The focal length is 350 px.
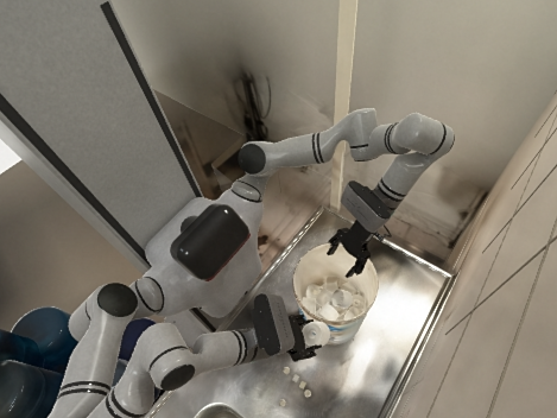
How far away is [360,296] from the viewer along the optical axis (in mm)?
1036

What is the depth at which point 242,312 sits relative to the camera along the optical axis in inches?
44.57

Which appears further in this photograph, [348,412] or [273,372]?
[273,372]

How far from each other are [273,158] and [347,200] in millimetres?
265

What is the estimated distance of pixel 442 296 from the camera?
107.8cm

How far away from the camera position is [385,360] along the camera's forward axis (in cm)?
99.2

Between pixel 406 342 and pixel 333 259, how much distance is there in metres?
0.35

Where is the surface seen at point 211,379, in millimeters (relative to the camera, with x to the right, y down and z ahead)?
(-194, 507, 1024)

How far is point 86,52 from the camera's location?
1.849 feet

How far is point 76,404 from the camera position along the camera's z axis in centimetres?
52.5

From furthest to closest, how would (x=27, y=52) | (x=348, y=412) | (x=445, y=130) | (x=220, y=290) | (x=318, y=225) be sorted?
(x=318, y=225) > (x=348, y=412) > (x=220, y=290) > (x=445, y=130) > (x=27, y=52)

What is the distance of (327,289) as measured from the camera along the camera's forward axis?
1064mm

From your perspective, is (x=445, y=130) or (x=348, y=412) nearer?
(x=445, y=130)

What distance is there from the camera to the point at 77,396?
1.757 ft

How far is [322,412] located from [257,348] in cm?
51.9

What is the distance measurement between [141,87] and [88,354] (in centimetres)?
46.0

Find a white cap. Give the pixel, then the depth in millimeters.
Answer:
[318, 340], 702 millimeters

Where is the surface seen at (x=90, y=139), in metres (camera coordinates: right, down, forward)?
(-0.307, -0.113, 0.626)
